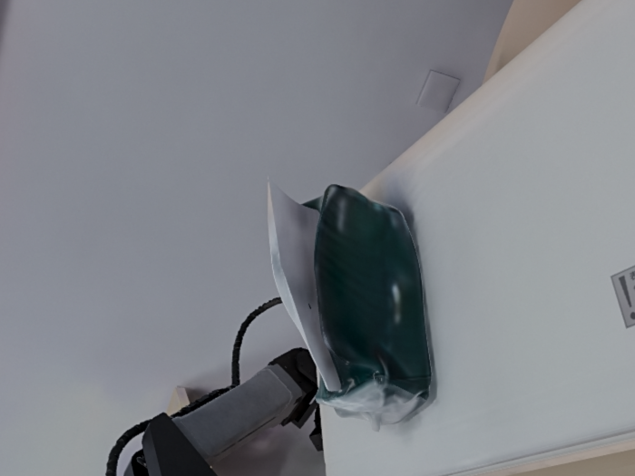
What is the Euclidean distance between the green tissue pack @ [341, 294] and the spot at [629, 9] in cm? 25 cm.
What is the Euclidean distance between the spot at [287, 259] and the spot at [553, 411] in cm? 20 cm.
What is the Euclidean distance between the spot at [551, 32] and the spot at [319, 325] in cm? 25 cm.
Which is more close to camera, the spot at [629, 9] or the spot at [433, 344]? The spot at [629, 9].
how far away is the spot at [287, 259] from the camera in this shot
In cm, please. 50 cm.
